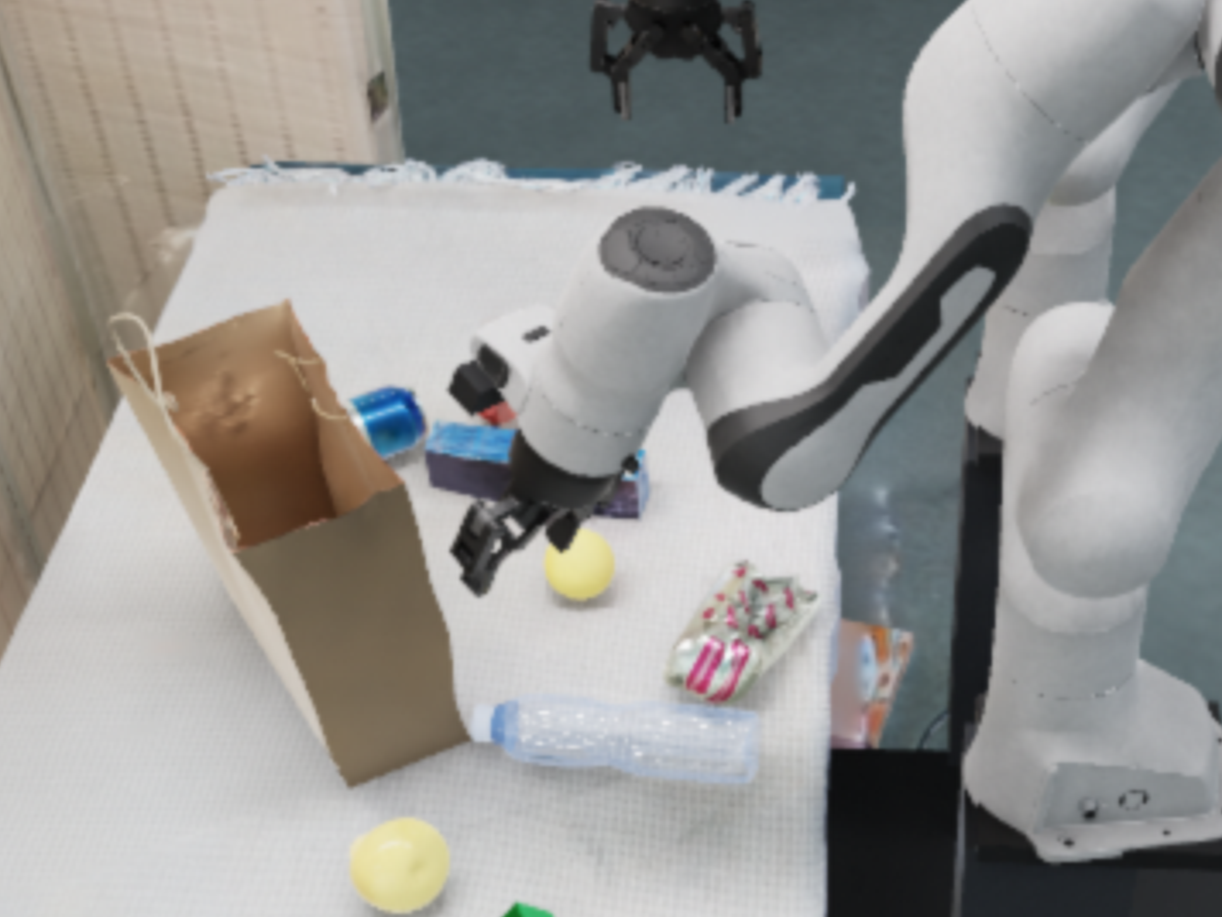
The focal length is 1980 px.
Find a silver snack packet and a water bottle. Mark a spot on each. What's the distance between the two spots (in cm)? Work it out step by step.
Silver snack packet: at (760, 623), depth: about 168.7 cm
Water bottle: at (695, 733), depth: about 158.4 cm
Difference across the image: about 10.6 cm
Depth difference = 168.7 - 158.4 = 10.3 cm
Straight-line distance = sqrt(difference across the image^2 + depth difference^2) = sqrt(10.6^2 + 10.3^2) = 14.8 cm
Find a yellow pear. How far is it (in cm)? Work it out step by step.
Pixel: (382, 877)
Edge pixels: (350, 865), (448, 865)
Apparent span = 448 - 350 = 98 px
Actual span: about 7.3 cm
Depth = focal length * actual span / apparent span = 1980 * 7.3 / 98 = 147.5 cm
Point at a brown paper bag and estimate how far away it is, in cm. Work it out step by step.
Pixel: (351, 640)
Edge pixels: (205, 329), (431, 755)
Apparent span = sqrt((431 - 205)^2 + (755 - 329)^2) = 482 px
Actual span: about 38.8 cm
Depth = focal length * actual span / apparent span = 1980 * 38.8 / 482 = 159.4 cm
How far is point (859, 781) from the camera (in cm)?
240.8
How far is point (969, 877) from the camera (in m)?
1.607
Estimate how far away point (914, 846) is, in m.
2.335
